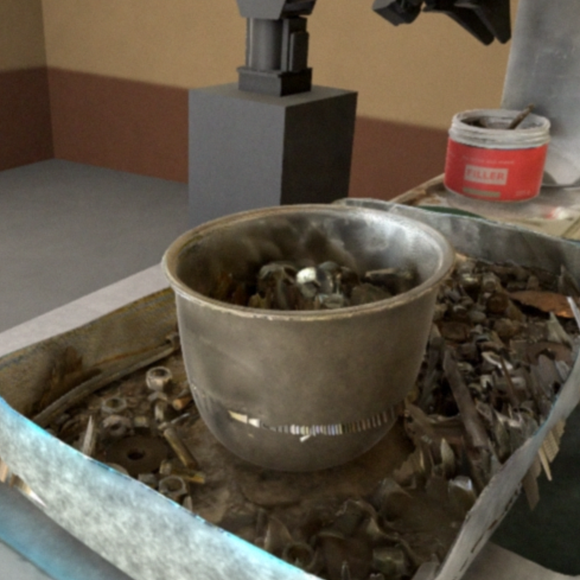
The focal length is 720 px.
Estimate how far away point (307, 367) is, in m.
0.296
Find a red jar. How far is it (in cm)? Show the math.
Location: (488, 155)
Edge pixels: (447, 151), (545, 161)
Apparent size = √((545 - 447)² + (161 - 151)²) = 99 px
Actual size ≈ 10.1 cm
Depth = focal length · actual size / apparent size = 720 · 10.1 / 99 = 73.5 cm
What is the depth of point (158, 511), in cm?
28.4
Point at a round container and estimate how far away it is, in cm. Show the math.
Location: (230, 352)
Edge pixels: (185, 363), (435, 304)
Apparent size = √((435 - 185)² + (363 - 304)²) = 257 px
Actual size ≈ 11.6 cm
Depth = focal length · actual size / apparent size = 720 · 11.6 / 257 = 32.5 cm
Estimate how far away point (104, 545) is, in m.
0.306
